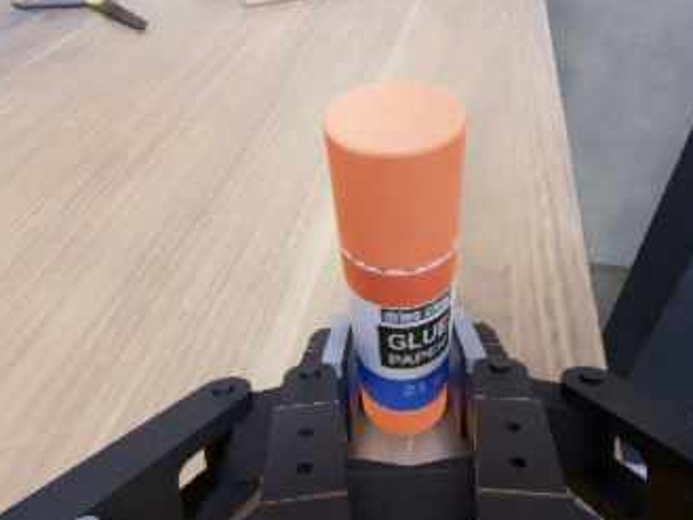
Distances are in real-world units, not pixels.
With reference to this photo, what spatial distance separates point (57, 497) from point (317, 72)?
1.022 feet

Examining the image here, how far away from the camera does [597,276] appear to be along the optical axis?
1303 mm

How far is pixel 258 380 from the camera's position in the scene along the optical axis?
174 millimetres

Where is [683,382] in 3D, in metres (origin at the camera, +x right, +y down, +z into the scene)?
(0.535, 0.192, 0.747)

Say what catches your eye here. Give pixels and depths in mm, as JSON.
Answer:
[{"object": "orange glue stick", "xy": [420, 316], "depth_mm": 112}]

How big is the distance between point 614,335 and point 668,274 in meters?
0.237

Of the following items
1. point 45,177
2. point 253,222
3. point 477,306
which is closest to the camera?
point 477,306

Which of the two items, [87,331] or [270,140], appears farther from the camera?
[270,140]

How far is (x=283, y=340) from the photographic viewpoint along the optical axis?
0.185 m

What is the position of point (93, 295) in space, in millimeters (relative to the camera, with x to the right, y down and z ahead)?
(-101, 14, 211)

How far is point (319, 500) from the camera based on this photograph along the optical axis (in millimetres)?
66

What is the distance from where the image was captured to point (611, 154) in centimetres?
109.8

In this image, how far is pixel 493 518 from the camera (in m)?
0.059

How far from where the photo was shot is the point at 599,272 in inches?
51.67

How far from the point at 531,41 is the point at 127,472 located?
374 millimetres

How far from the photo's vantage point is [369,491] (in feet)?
0.256

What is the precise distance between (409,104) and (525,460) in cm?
6.3

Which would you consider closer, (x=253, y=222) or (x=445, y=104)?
(x=445, y=104)
